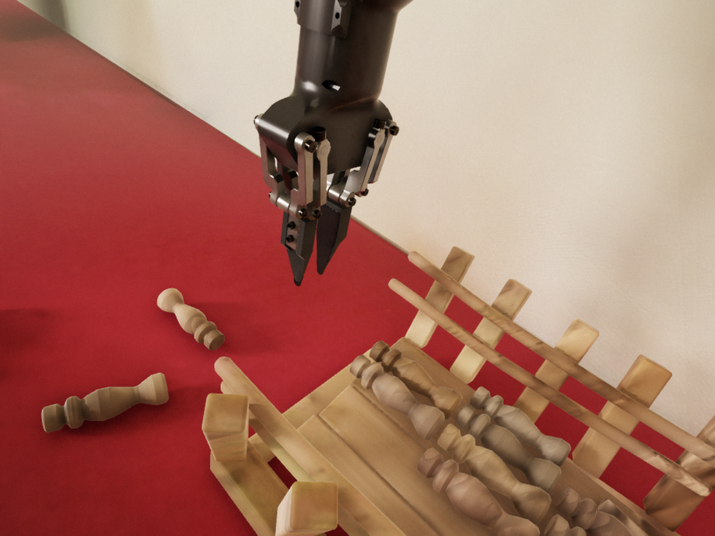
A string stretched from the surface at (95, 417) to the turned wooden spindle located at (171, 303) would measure 11.7cm.
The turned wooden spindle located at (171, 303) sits 38.0cm from the camera.
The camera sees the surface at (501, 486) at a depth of 26.1cm.
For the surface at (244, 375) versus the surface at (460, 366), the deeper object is the surface at (460, 366).
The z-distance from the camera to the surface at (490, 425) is 29.3cm.
